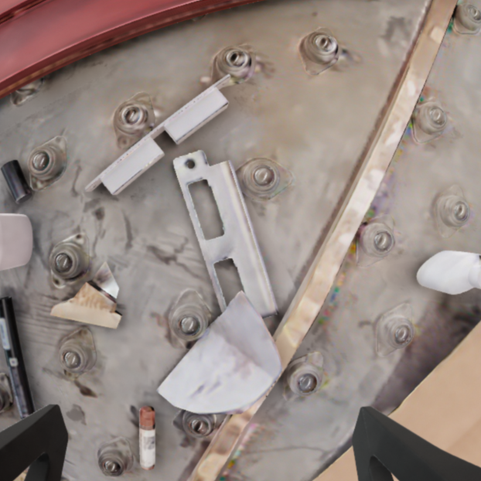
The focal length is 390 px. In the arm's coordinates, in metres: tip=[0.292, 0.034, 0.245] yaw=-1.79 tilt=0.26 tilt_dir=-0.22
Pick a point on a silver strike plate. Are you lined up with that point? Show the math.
Silver strike plate: pixel (243, 239)
Spot straight below the gripper: (214, 303)
Gap right in the image ≈ 0.019 m
Gap up in the image ≈ 0.046 m
Image right, in the arm's axes = (cos(yaw), sin(yaw)) = (cos(-1.79), sin(-1.79)) = (-0.217, -0.976)
Image up, in the arm's axes = (-sin(yaw), cos(yaw)) = (0.976, -0.217)
Move = gap right * image right + gap up * image up = 0.019 * (-0.217, -0.976) + 0.046 * (0.976, -0.217) = (0.041, -0.029) m
Goal = tip + move = (0.292, 0.034) + (0.041, -0.029) = (0.333, 0.005) m
Distance to move = sqrt(0.041^2 + (-0.029)^2) = 0.050 m
Lined up (within 0.02 m)? 0.050 >= 0.02, so no
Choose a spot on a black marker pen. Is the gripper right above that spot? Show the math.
Black marker pen: pixel (28, 408)
Spot straight below the gripper: (214, 303)
Gap right in the image ≈ -0.155 m
Gap up in the image ≈ -0.088 m
Image right, in the arm's axes = (cos(yaw), sin(yaw)) = (cos(-1.79), sin(-1.79)) = (-0.217, -0.976)
Image up, in the arm's axes = (-sin(yaw), cos(yaw)) = (0.976, -0.217)
Move = gap right * image right + gap up * image up = -0.155 * (-0.217, -0.976) + (-0.088) * (0.976, -0.217) = (-0.052, 0.170) m
Goal = tip + move = (0.292, 0.034) + (-0.052, 0.170) = (0.240, 0.204) m
Distance to move = sqrt((-0.052)^2 + 0.170^2) = 0.178 m
Lined up (within 0.02 m)? 0.178 >= 0.02, so no
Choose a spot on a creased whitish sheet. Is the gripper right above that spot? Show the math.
Creased whitish sheet: pixel (232, 350)
Spot straight below the gripper: (214, 303)
Gap right in the image ≈ 0.012 m
Gap up in the image ≈ -0.033 m
Image right, in the arm's axes = (cos(yaw), sin(yaw)) = (cos(-1.79), sin(-1.79)) = (-0.217, -0.976)
Image up, in the arm's axes = (-sin(yaw), cos(yaw)) = (0.976, -0.217)
Move = gap right * image right + gap up * image up = 0.012 * (-0.217, -0.976) + (-0.033) * (0.976, -0.217) = (-0.035, -0.005) m
Goal = tip + move = (0.292, 0.034) + (-0.035, -0.005) = (0.257, 0.029) m
Distance to move = sqrt((-0.035)^2 + (-0.005)^2) = 0.035 m
Lined up (within 0.02 m)? 0.035 >= 0.02, so no
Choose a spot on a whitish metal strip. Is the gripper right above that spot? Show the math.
Whitish metal strip: pixel (131, 160)
Spot straight below the gripper: (214, 303)
Gap right in the image ≈ -0.058 m
Gap up in the image ≈ 0.102 m
Image right, in the arm's axes = (cos(yaw), sin(yaw)) = (cos(-1.79), sin(-1.79)) = (-0.217, -0.976)
Image up, in the arm's axes = (-sin(yaw), cos(yaw)) = (0.976, -0.217)
Move = gap right * image right + gap up * image up = -0.058 * (-0.217, -0.976) + 0.102 * (0.976, -0.217) = (0.112, 0.034) m
Goal = tip + move = (0.292, 0.034) + (0.112, 0.034) = (0.404, 0.068) m
Distance to move = sqrt(0.112^2 + 0.034^2) = 0.117 m
Lined up (within 0.02 m)? 0.117 >= 0.02, so no
